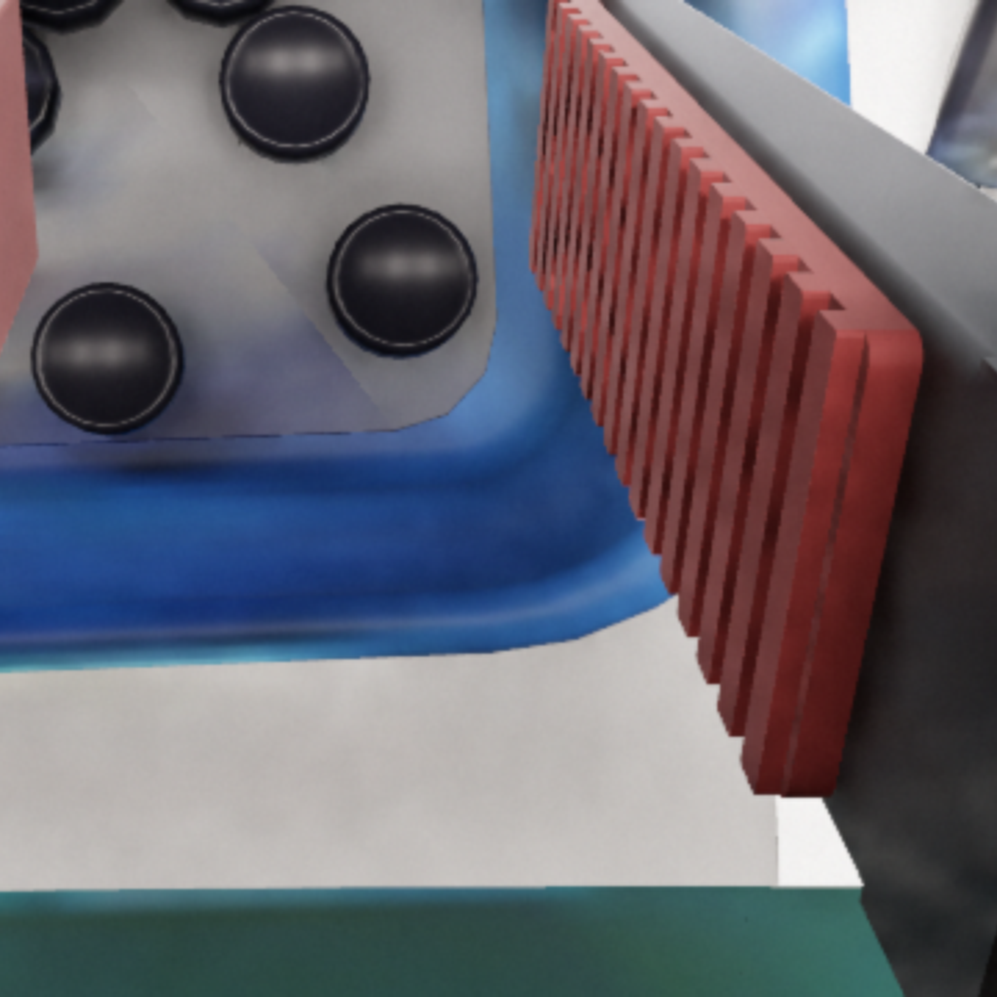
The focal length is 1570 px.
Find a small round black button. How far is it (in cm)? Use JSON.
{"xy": [286, 65], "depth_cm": 17.0}
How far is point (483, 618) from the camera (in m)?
0.14
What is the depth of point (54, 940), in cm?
17.7
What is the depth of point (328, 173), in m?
0.17
